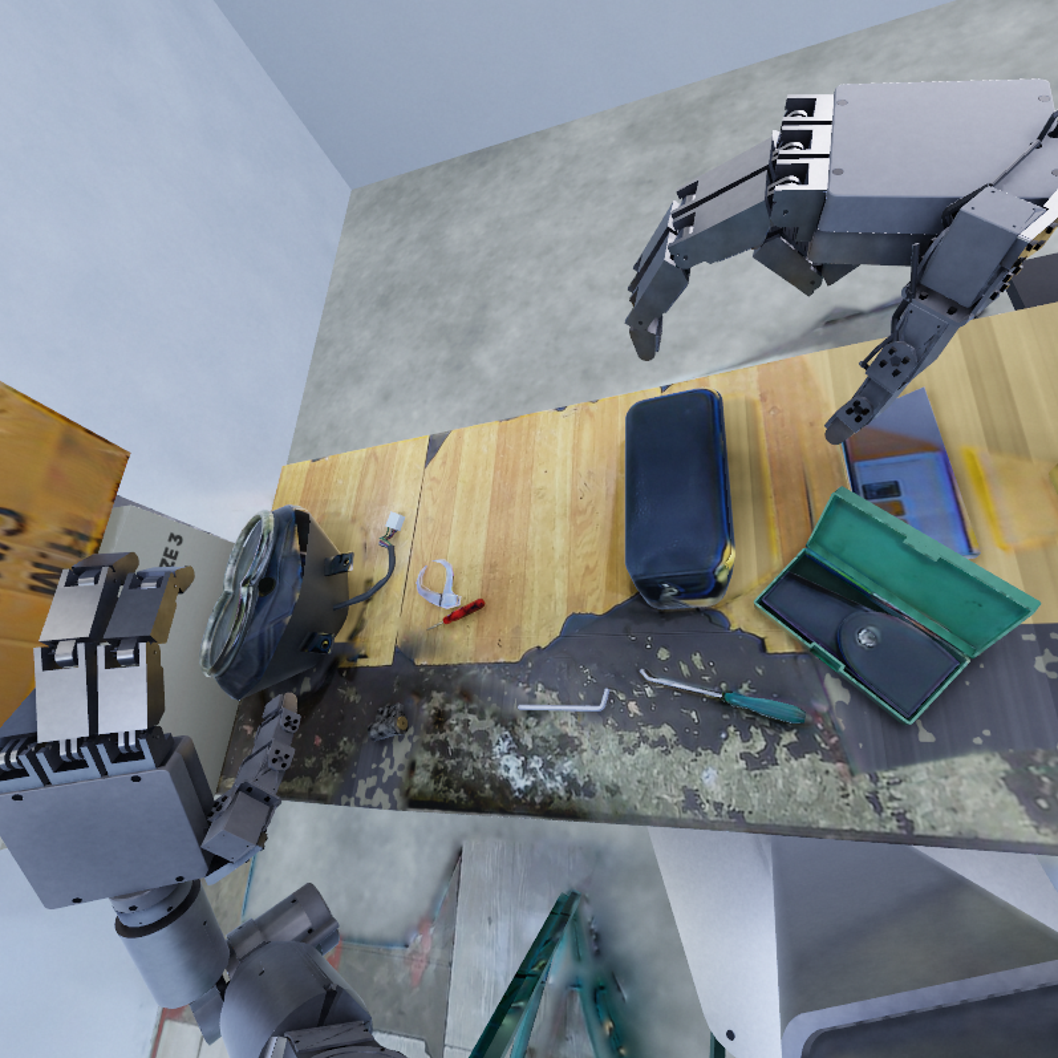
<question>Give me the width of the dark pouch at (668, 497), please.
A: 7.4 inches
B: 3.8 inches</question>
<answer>B: 3.8 inches</answer>
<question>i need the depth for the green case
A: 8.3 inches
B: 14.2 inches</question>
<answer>B: 14.2 inches</answer>
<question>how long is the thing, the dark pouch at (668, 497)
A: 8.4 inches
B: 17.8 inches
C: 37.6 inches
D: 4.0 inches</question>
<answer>A: 8.4 inches</answer>
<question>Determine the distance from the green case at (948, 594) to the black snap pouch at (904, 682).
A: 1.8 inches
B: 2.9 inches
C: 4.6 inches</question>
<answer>B: 2.9 inches</answer>
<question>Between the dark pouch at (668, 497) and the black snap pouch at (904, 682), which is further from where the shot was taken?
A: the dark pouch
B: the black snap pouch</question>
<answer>A: the dark pouch</answer>
